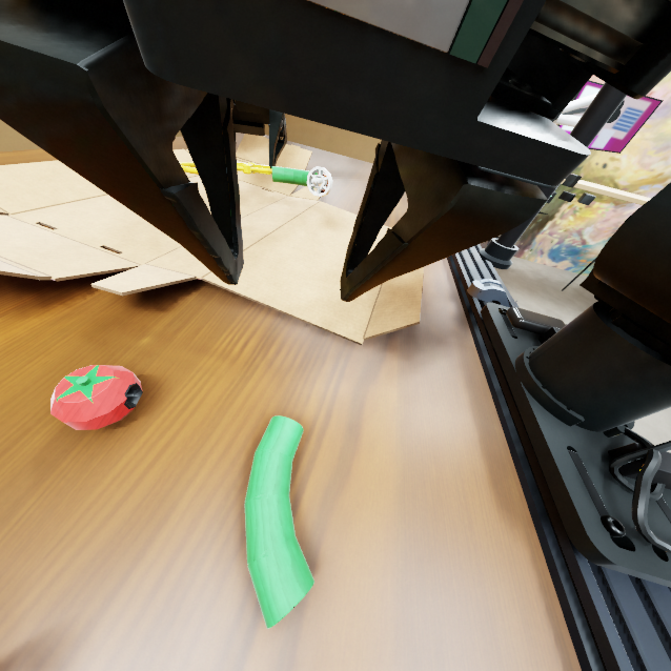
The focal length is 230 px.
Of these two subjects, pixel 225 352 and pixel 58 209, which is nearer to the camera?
pixel 225 352

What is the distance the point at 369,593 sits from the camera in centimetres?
10.4

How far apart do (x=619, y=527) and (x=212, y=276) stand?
0.318 meters

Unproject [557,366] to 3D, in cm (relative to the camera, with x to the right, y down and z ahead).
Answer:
(14.4, 1.9, 14.7)

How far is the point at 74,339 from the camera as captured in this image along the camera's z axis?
0.535 feet

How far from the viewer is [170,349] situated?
0.171 m

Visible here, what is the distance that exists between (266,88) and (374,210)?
0.229ft

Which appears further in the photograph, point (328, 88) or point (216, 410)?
point (216, 410)

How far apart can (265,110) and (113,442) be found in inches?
18.27

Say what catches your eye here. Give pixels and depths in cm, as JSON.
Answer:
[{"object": "wheel", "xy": [320, 168], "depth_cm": 28.8}, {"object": "green curved tube", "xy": [263, 515], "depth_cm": 10.0}, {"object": "tomato", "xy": [79, 402], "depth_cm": 11.1}]

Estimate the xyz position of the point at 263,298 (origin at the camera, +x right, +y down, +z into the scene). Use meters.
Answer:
(-0.070, -0.037, 0.218)

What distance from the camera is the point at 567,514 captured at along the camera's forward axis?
115 millimetres

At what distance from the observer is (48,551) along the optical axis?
96mm

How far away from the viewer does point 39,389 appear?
0.448ft

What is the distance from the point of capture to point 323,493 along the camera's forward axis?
5.00 inches

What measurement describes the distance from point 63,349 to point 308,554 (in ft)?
0.675

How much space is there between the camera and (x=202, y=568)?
3.95 inches

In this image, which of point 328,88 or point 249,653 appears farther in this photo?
point 249,653
